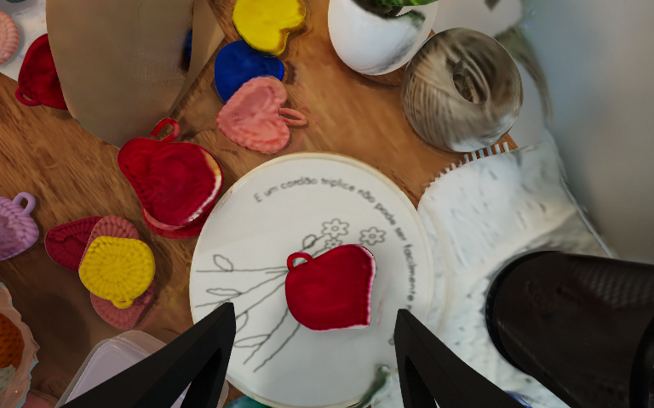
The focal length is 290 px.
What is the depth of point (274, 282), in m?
0.180
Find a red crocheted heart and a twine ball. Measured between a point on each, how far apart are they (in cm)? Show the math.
Red crocheted heart: at (312, 289), depth ≈ 17.3 cm
Twine ball: at (457, 105), depth ≈ 15.8 cm
Difference in the image plane ≈ 13.2 cm
Depth difference = 17.3 − 15.8 = 1.5 cm
Total distance = √(difference in the image plane² + depth difference²) = √(13.2² + 1.5²) = 13.3 cm
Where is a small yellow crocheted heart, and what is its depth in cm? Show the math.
Pixel: (129, 273)
Edge pixels: (87, 250), (149, 285)
Apparent size = √((149 − 87)² + (285 − 250)²) = 71 px
Physical size ≈ 4.4 cm
Distance from the camera = focal length × physical size / apparent size = 290 × 4.4 / 71 = 18.0 cm
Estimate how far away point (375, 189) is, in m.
0.183
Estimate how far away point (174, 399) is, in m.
0.066
